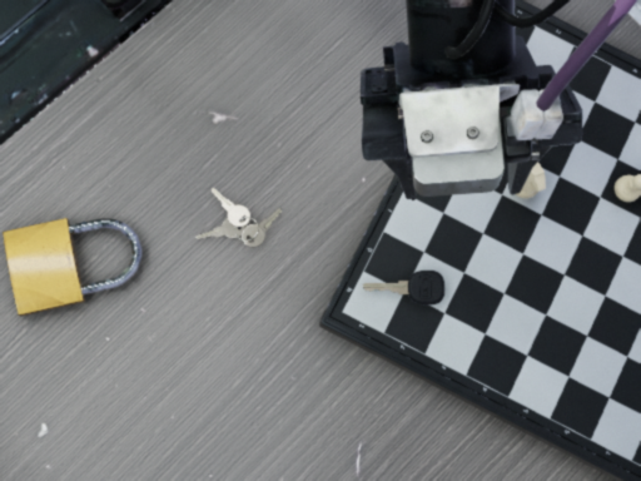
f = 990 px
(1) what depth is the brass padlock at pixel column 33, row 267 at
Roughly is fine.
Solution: 0.76 meters
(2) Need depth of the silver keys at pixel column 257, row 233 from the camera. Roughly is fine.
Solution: 0.78 meters
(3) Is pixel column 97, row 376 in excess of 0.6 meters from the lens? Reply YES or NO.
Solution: YES
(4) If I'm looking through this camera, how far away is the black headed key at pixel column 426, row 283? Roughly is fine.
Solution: 0.77 meters
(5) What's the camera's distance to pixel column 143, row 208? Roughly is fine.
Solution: 0.79 meters
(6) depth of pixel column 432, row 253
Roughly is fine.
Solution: 0.78 meters
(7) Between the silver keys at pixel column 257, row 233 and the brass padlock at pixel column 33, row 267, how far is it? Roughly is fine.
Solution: 0.17 meters
